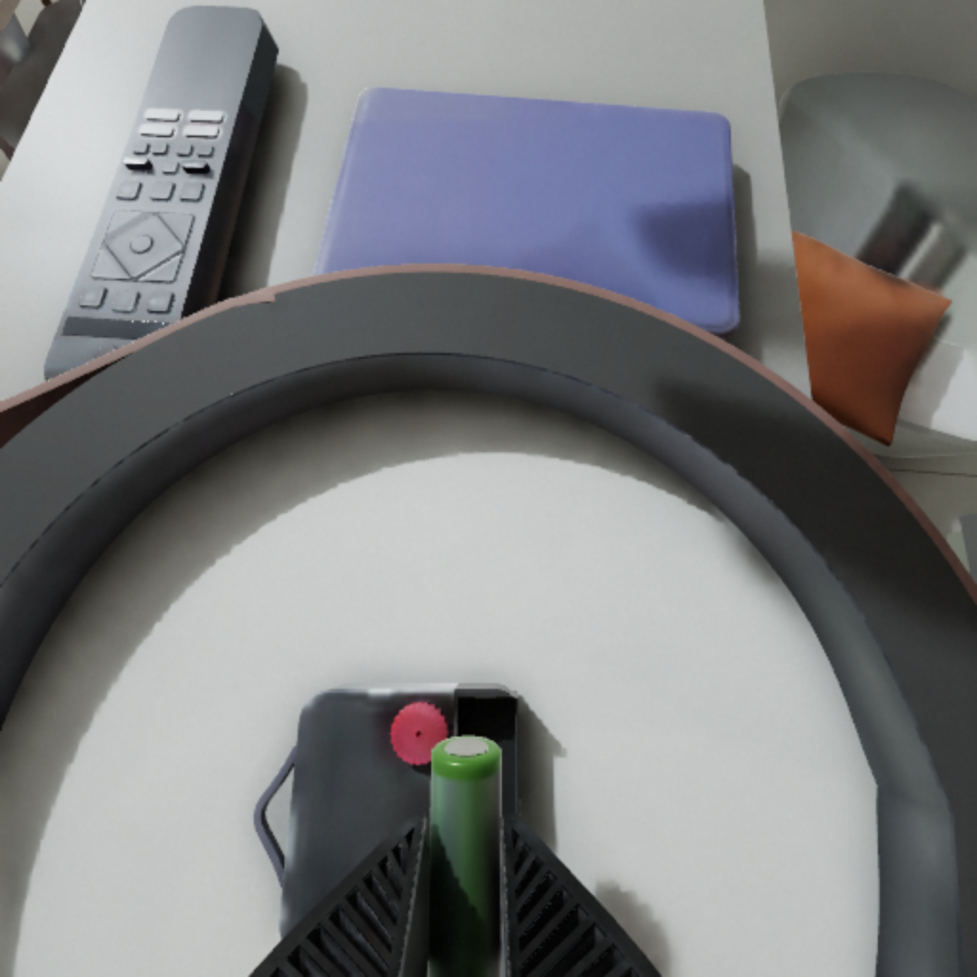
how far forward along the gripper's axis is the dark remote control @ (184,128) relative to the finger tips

5.5 inches

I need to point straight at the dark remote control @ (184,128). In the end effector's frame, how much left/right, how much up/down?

4.7 inches to the left, 8.0 inches up

